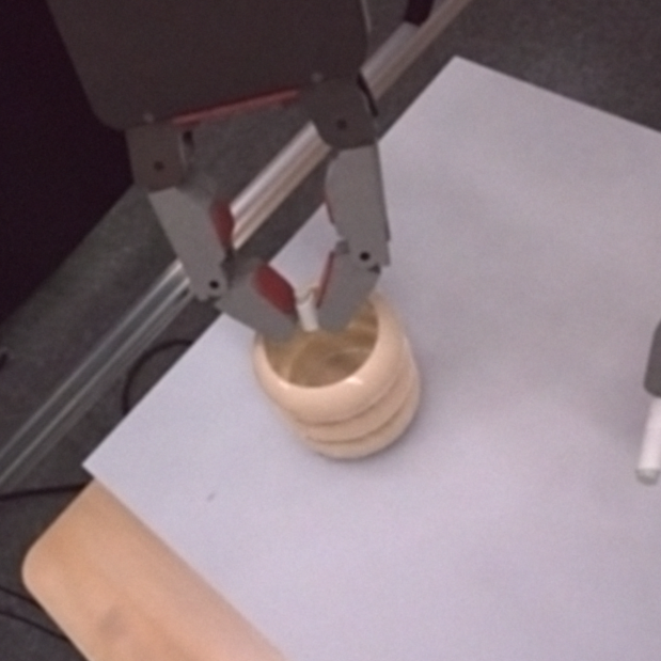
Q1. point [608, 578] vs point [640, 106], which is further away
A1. Point [640, 106] lies farther out.

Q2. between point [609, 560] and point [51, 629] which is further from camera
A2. Point [51, 629] is more distant.

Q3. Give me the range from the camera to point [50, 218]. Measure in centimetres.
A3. Roughly 155.6 centimetres from the viewpoint.

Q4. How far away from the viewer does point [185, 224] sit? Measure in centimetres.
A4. It's 45.8 centimetres away.

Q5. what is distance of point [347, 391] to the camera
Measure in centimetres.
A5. Maybe 51.1 centimetres.

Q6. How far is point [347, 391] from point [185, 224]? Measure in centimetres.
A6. Estimated: 14.4 centimetres.

